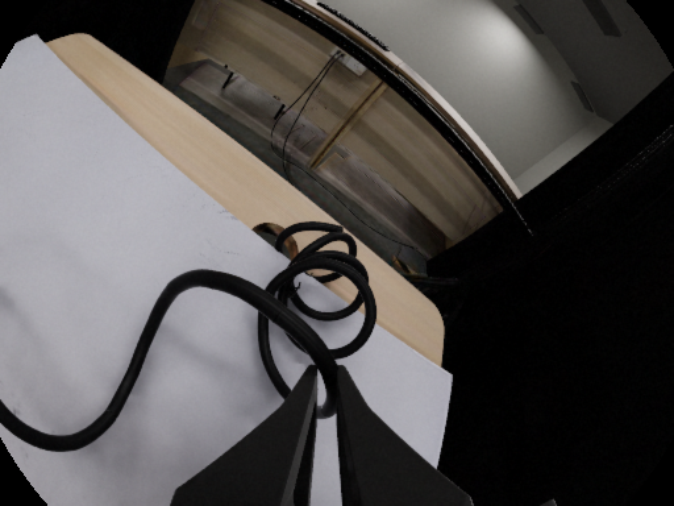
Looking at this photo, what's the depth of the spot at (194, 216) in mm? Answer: 186mm
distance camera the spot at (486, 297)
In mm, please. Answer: 1239mm
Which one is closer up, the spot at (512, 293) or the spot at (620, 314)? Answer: the spot at (620, 314)
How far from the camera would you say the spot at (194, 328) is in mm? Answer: 149mm
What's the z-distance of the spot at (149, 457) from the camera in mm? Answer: 91mm
